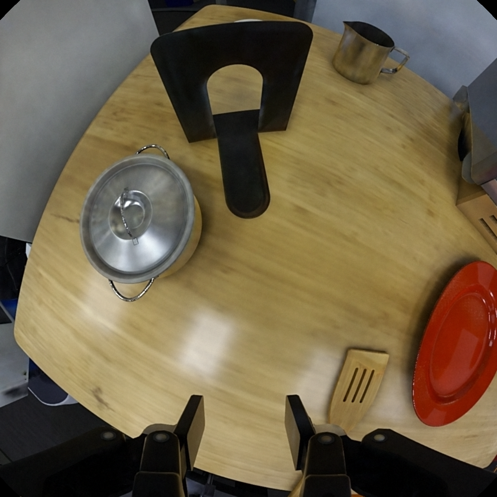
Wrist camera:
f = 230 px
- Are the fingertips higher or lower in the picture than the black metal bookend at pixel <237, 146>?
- lower
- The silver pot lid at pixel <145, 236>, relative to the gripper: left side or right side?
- left
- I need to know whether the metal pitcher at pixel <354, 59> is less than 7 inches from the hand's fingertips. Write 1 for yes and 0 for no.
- 0
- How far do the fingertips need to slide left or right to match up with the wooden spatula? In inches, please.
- 5 inches to the right
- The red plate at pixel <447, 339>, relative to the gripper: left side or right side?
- right
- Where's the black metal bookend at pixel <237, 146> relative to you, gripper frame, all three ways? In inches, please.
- 0 inches to the left, 9 inches up, 5 inches forward
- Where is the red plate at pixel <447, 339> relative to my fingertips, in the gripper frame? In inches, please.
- 11 inches to the right, 1 inch down, 5 inches forward
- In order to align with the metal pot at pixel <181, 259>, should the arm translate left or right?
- left
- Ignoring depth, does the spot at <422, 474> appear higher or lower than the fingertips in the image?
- lower
